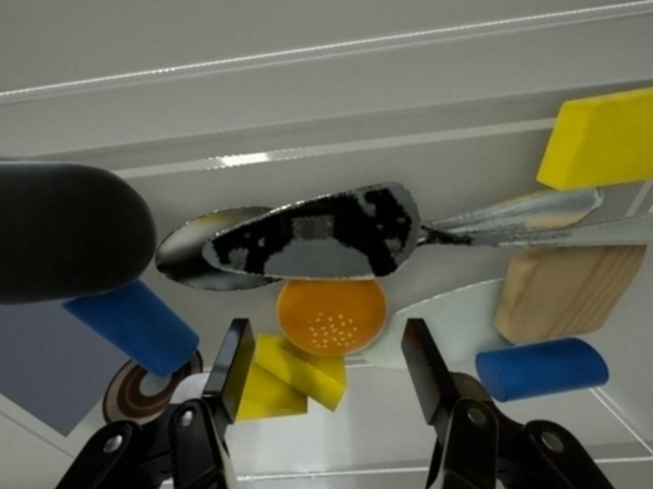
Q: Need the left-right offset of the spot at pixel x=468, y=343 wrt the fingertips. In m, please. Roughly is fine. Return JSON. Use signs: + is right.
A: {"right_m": 0.09}
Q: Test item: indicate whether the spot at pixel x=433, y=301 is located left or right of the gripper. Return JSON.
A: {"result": "right"}
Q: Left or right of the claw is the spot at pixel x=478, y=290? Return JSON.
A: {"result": "right"}
